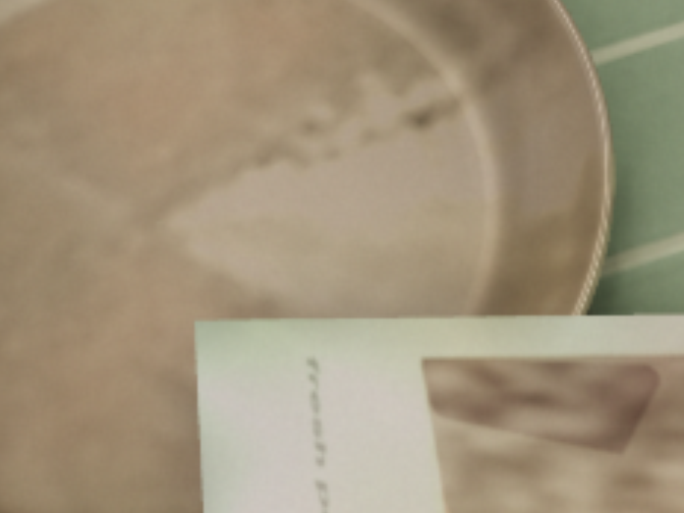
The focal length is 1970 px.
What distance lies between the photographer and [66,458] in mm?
284

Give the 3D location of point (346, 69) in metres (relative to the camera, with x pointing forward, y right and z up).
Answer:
(0.315, 0.001, 0.030)

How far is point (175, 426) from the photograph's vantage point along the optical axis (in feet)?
0.932

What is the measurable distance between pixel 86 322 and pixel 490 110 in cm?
7.0

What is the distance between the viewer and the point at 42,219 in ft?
1.007

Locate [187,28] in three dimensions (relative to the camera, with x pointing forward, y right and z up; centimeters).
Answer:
(32.4, -2.5, 3.7)

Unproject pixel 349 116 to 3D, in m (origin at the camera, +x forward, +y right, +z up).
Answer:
(0.310, 0.001, 0.022)

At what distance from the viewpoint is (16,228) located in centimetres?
30.7

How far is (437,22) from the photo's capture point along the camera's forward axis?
316 mm

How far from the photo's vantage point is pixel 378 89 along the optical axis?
312 millimetres

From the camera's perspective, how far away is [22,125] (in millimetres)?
318

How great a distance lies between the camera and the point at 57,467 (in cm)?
28.3

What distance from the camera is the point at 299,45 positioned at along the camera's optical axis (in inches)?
12.55

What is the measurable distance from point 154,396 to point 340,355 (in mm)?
34
